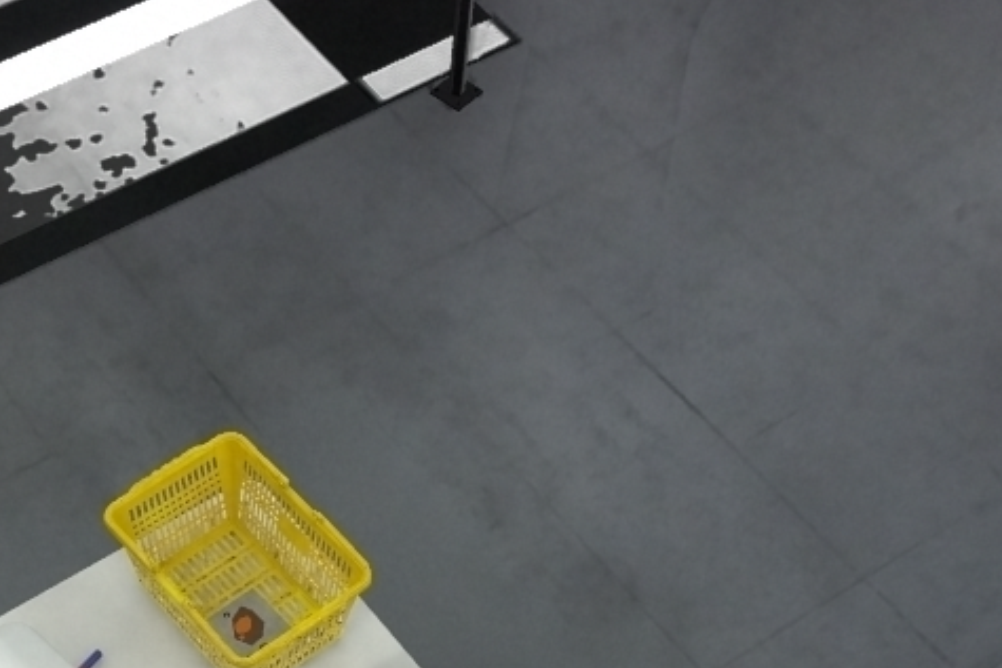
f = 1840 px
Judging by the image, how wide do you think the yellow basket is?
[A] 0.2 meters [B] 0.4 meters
[B]

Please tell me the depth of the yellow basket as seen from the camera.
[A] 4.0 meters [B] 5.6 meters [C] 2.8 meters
[C]

